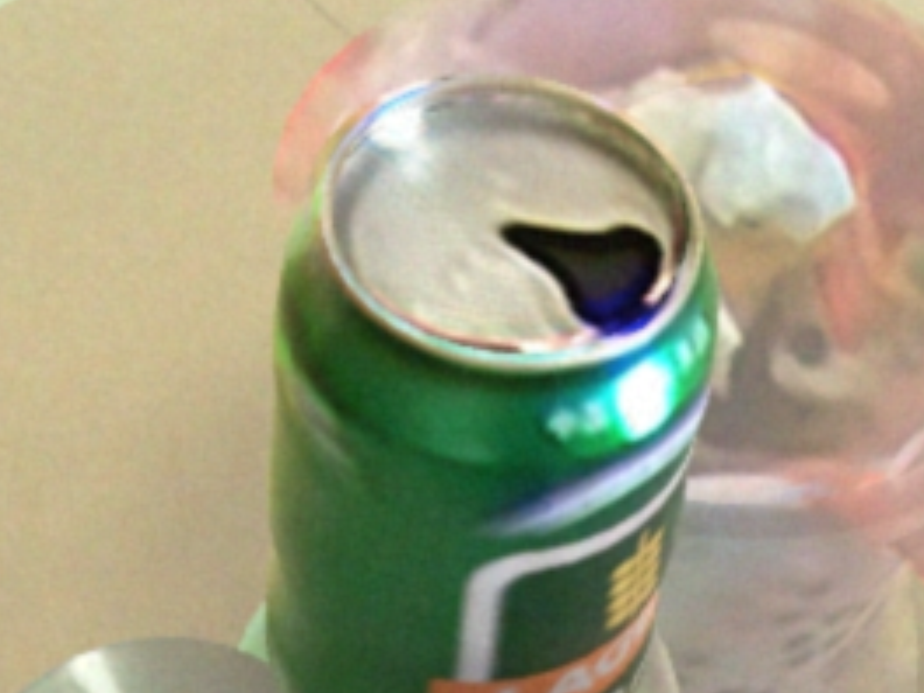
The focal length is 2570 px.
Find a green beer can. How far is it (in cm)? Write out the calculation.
Position in the image: (495, 512)
Endpoints: (273, 394), (685, 476)
Size in the image = √((685 - 273)² + (476 - 394)²) = 420 px
True size ≈ 6.2 cm
Depth = focal length · true size / size in the image = 2570 · 6.2 / 420 = 37.9 cm
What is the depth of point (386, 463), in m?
0.361
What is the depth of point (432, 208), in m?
0.369
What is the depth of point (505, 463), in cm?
35.7
